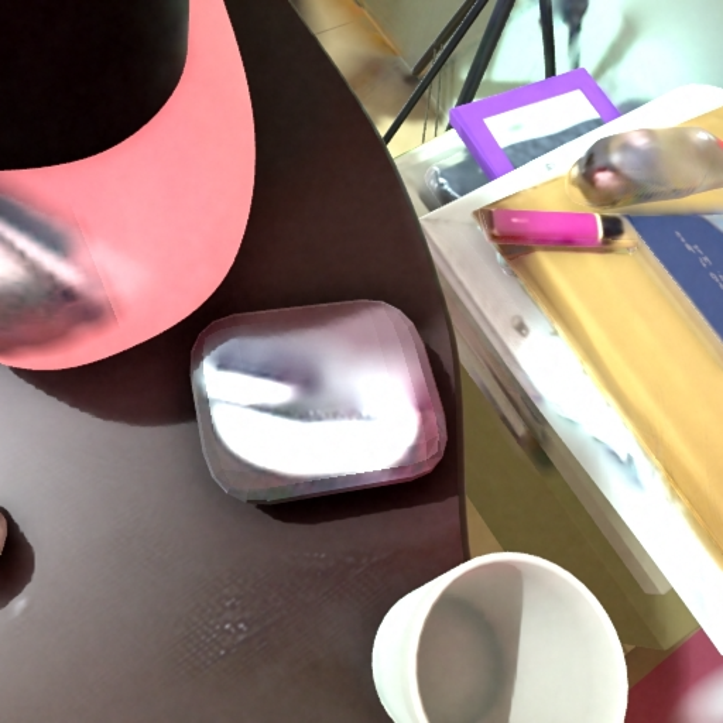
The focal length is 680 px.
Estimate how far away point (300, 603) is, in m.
0.169
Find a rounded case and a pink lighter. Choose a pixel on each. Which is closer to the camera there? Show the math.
Rounded case: at (290, 390), depth ≈ 16.7 cm
Pink lighter: at (527, 220), depth ≈ 56.6 cm
Comparison: 16.7 < 56.6
Closer to the camera: rounded case
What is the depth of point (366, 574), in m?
0.174
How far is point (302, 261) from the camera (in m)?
0.206
